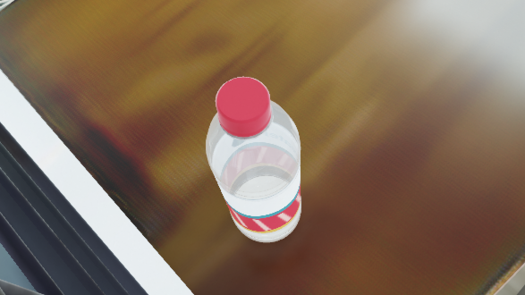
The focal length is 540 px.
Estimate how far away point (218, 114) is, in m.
0.31
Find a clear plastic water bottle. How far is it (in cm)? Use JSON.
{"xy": [266, 209], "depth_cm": 39.6}
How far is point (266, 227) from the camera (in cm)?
44.1
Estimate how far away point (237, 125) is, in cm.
30.4
